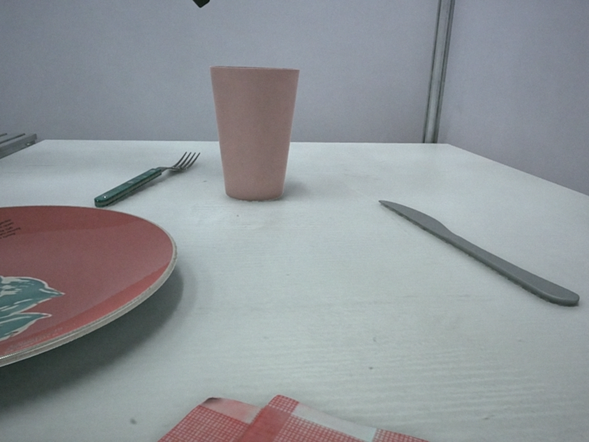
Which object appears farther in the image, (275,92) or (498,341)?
(275,92)

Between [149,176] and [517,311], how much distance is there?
38.9 cm

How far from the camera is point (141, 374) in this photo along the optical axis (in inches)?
8.17

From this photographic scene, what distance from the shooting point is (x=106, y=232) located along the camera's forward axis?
333mm

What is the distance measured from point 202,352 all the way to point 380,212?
0.884 ft

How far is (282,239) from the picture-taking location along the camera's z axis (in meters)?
0.373

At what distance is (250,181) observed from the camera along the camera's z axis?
461 millimetres

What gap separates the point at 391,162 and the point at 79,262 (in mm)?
495

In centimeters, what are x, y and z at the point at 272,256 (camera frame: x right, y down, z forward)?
(-1.6, 2.6, 33.9)

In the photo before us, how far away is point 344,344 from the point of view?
235mm

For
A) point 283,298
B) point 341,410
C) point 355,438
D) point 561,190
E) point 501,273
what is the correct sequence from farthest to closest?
point 561,190 → point 501,273 → point 283,298 → point 341,410 → point 355,438

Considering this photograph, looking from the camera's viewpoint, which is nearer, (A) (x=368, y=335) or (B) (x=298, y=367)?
(B) (x=298, y=367)

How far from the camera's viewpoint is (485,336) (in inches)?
9.68

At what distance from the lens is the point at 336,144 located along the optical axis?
2.717ft

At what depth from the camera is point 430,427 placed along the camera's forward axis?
0.599 feet

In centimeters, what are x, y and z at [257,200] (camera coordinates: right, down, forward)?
(-3.7, -2.0, 47.0)

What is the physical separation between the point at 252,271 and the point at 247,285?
0.068 ft
